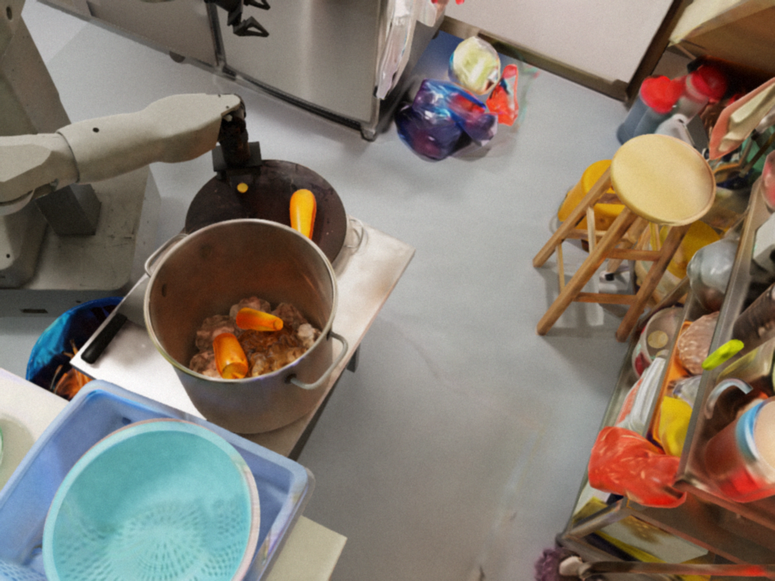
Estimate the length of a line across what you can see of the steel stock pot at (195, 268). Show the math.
Physical span ≈ 40.0 cm
Edge pixels: (217, 223), (278, 428)
Span in pixels = √((278 − 217)² + (428 − 223)²) = 214 px
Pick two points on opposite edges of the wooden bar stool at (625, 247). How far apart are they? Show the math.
Physical span ≈ 32.7 cm
Edge pixels: (571, 213), (664, 272)
Span in pixels = √((664 − 571)² + (272 − 213)²) = 110 px
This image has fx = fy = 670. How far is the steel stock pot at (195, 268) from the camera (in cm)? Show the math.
Depth = focal length × physical span ÷ span in pixels = 670 × 40.0 ÷ 214 = 125.2 cm
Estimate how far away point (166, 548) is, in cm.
110.2
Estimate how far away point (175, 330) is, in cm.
126.5
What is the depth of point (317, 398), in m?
1.32
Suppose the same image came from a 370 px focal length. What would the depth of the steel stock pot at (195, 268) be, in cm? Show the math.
Depth = focal length × physical span ÷ span in pixels = 370 × 40.0 ÷ 214 = 69.2 cm
